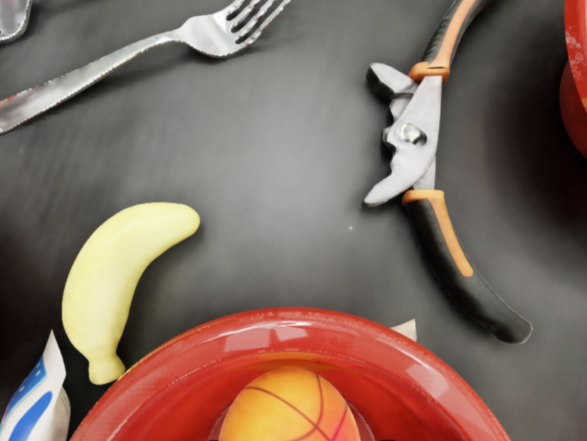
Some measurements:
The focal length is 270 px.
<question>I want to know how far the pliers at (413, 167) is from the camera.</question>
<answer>That's 0.142 meters.</answer>
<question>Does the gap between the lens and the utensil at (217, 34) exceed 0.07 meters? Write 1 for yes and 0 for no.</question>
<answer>1</answer>
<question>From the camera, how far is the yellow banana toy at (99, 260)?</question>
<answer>0.113 meters or so.</answer>
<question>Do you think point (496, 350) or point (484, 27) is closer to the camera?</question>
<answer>That's point (496, 350).</answer>
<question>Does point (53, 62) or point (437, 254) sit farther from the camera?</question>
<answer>point (53, 62)</answer>
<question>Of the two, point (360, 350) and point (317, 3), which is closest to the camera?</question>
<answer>Point (360, 350) is closer.</answer>
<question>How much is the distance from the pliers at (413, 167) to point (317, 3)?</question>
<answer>It's about 0.110 meters.</answer>
